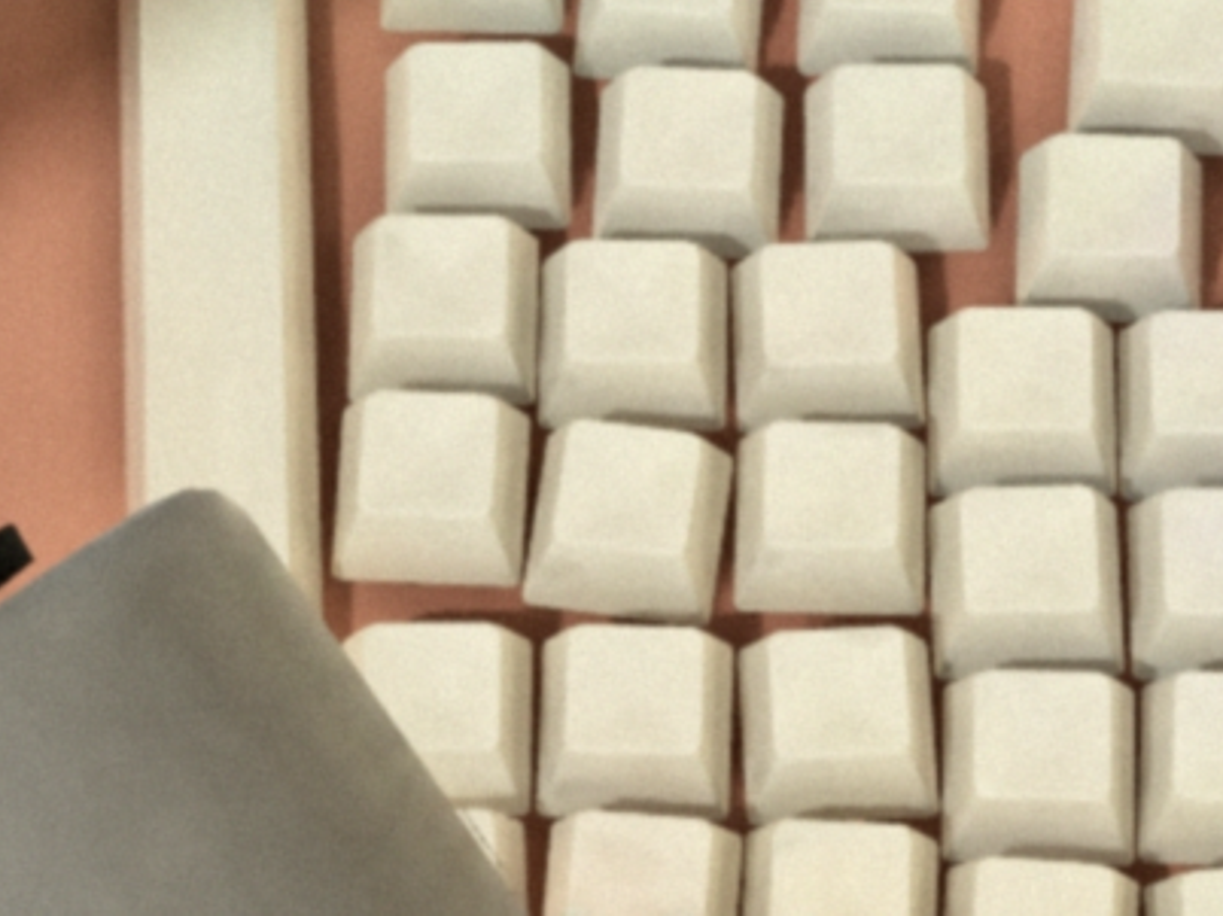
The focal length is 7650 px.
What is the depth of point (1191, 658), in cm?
70.6
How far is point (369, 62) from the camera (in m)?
0.735
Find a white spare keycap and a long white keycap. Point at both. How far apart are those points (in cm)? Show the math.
White spare keycap: pixel (649, 552), depth: about 70.2 cm
Long white keycap: pixel (244, 89), depth: about 72.2 cm
Gap across the image: about 5.8 cm
Depth gap = 72.2 - 70.2 = 2.0 cm
Straight-line distance = sqrt(gap across the image^2 + depth gap^2) = sqrt(5.8^2 + 2.0^2) = 6.1 cm
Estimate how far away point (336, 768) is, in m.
0.321
